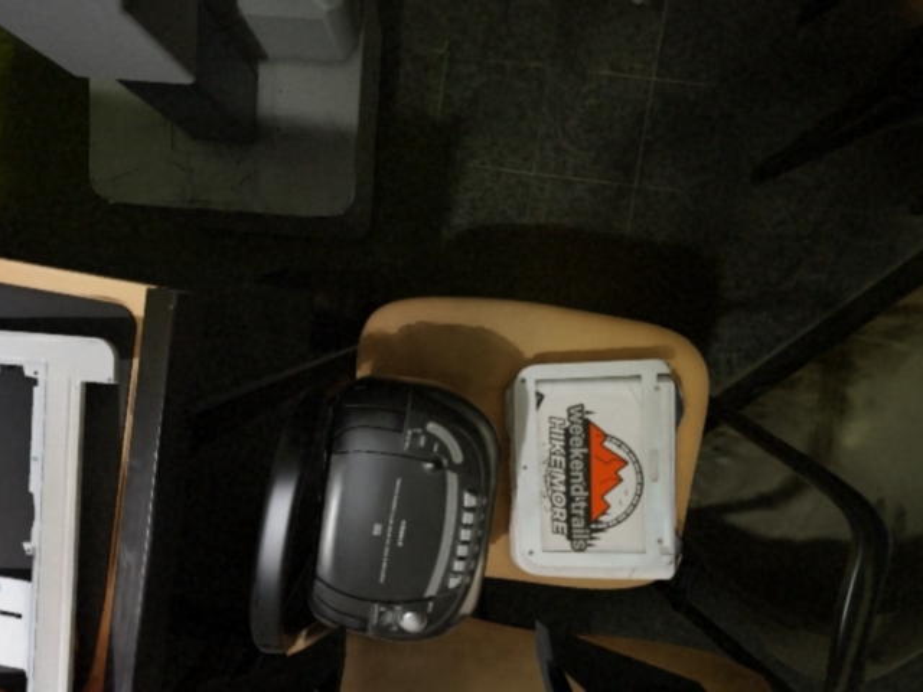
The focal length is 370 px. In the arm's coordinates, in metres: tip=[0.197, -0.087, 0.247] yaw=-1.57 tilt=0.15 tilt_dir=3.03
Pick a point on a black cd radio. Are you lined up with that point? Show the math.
Black cd radio: at (426, 502)
Going straight down, the gripper lands at: (436, 457)
Offset right in the image ≈ -0.010 m
Offset up in the image ≈ -0.044 m
Image right, in the arm's axes = (cos(yaw), sin(yaw)) = (cos(-1.57), sin(-1.57)) = (0.001, -1.000)
Image up, in the arm's axes = (-sin(yaw), cos(yaw)) = (1.000, 0.001)
Move = offset right × image right + offset up × image up = -0.010 × (0.001, -1.000) + (-0.044) × (1.000, 0.001) = (-0.044, 0.010) m
Goal = tip + move = (0.197, -0.087) + (-0.044, 0.010) = (0.153, -0.077) m
Distance to move = √((-0.044)² + 0.010²) = 0.045 m
Lined up (within 0.02 m)? 0.045 ≥ 0.02, so no
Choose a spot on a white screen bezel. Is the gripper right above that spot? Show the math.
White screen bezel: at (664, 516)
Going straight down, the gripper lands at: (436, 457)
Offset right in the image ≈ 0.281 m
Offset up in the image ≈ -0.113 m
Image right, in the arm's axes = (cos(yaw), sin(yaw)) = (cos(-1.57), sin(-1.57)) = (0.001, -1.000)
Image up, in the arm's axes = (-sin(yaw), cos(yaw)) = (1.000, 0.001)
Move = offset right × image right + offset up × image up = 0.281 × (0.001, -1.000) + (-0.113) × (1.000, 0.001) = (-0.113, -0.281) m
Goal = tip + move = (0.197, -0.087) + (-0.113, -0.281) = (0.084, -0.368) m
Distance to move = √((-0.113)² + (-0.281)²) = 0.303 m
Lined up (within 0.02 m)? 0.303 ≥ 0.02, so no
